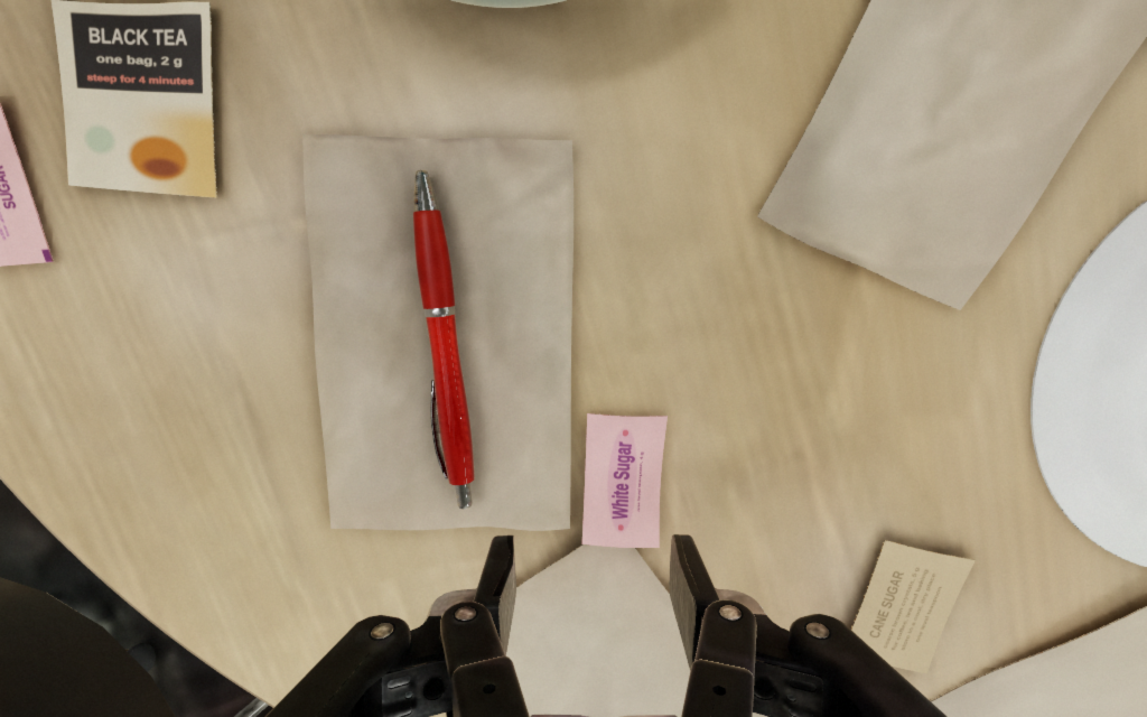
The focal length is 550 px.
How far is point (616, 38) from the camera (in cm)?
20.9
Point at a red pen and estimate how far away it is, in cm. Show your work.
Pixel: (451, 465)
Edge pixels: (420, 170), (461, 508)
Apparent span = sqrt((461 - 420)^2 + (508 - 170)^2) = 340 px
Real span: about 13.7 cm
Distance = focal length * real span / apparent span = 550 * 13.7 / 340 = 22.2 cm
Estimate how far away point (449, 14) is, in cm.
20.6
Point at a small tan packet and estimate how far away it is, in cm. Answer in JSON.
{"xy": [896, 598], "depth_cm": 25.2}
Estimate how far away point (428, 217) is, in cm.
20.6
